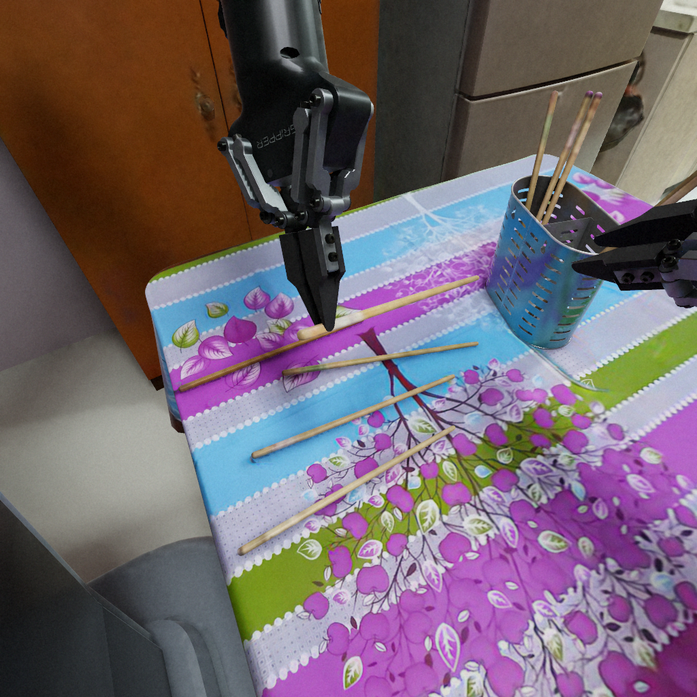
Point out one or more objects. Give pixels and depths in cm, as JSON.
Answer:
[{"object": "tan wooden chopstick", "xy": [420, 297], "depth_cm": 32.6}, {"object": "brown wooden chopstick", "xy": [198, 382], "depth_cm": 47.2}]

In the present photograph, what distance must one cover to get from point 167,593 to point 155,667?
0.19m

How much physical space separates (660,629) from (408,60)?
1224mm

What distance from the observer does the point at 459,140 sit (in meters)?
1.02

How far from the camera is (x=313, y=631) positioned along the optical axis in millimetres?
322

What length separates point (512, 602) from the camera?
0.33m

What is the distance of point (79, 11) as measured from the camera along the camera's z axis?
696 mm

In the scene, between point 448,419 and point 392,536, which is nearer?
point 392,536

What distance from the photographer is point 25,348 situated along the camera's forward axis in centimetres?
139.8

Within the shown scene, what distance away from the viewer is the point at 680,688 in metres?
0.29

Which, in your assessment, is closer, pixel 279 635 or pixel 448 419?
pixel 279 635

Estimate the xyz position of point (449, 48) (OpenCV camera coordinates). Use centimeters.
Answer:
(22.7, -67.4, 94.3)

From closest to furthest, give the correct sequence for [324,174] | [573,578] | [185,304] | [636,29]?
[324,174] < [573,578] < [185,304] < [636,29]

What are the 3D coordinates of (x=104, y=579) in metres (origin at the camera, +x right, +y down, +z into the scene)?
(-0.445, 0.421, 0.765)

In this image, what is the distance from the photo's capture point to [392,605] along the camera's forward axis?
1.090ft

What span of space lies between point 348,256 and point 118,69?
585mm

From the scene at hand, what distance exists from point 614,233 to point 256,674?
0.39 m

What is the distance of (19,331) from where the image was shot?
1351 millimetres
